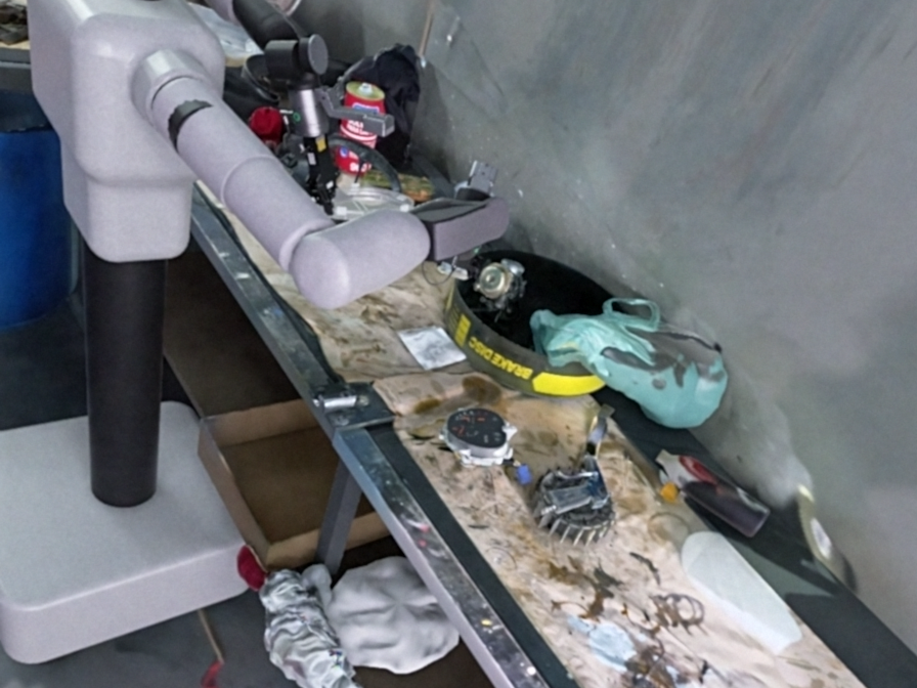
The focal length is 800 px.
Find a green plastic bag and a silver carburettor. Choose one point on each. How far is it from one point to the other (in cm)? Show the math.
Green plastic bag: pixel (677, 371), depth ≈ 148.9 cm
Silver carburettor: pixel (503, 278), depth ≈ 158.3 cm
Offset across the image ≈ 38.1 cm
Depth offset = 158.3 - 148.9 = 9.4 cm
Distance = √(offset across the image² + depth offset²) = √(38.1² + 9.4²) = 39.2 cm
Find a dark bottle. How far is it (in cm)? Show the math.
Pixel: (745, 516)
Opposite edges: (659, 455), (762, 525)
Size in the image = √((762 - 659)² + (525 - 455)²) = 125 px
Physical size ≈ 22.3 cm
Depth = focal length × physical size / size in the image = 800 × 22.3 / 125 = 142.7 cm
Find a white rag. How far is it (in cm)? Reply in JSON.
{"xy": [397, 619], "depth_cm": 155.8}
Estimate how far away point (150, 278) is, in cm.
134.2
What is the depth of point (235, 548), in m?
1.73
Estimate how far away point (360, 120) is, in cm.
136.9
